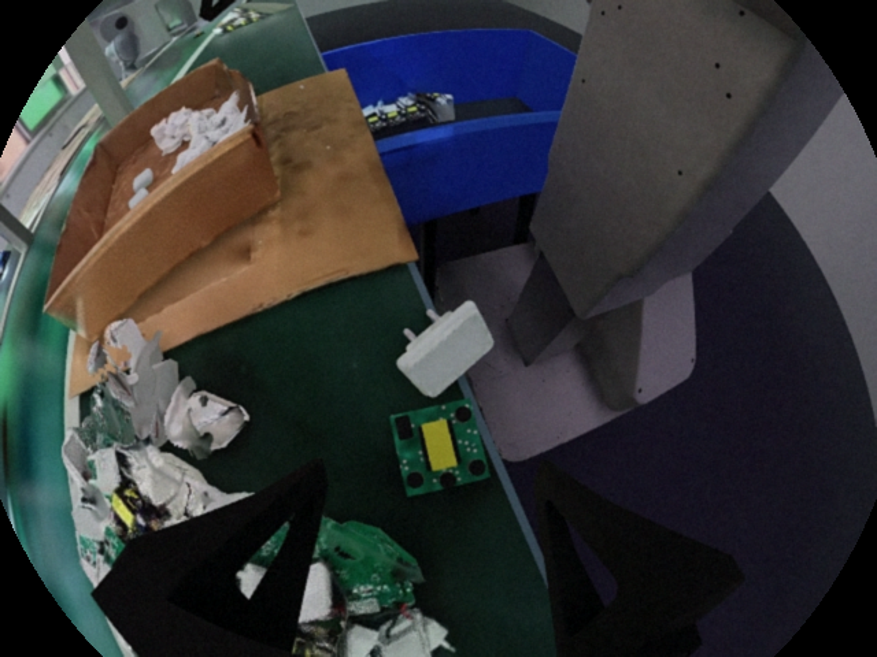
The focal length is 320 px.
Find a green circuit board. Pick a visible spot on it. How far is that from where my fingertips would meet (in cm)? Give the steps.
Where the fingertips would meet: at (430, 476), depth ≈ 10.7 cm
Green circuit board: at (454, 440), depth ≈ 15.6 cm
Forward = object depth − fingertip depth = 15.6 − 10.7 = 4.9 cm
Right of the fingertips ≈ 1.1 cm
Down from the fingertips ≈ 0.3 cm
Total distance = √(forward² + right² + down²) = √(4.9² + 1.1² + 0.3²) = 5.0 cm
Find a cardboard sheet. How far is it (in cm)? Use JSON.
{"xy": [254, 267], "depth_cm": 21.2}
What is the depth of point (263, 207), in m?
0.231
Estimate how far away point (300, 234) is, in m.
0.222
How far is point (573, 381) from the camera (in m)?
0.681
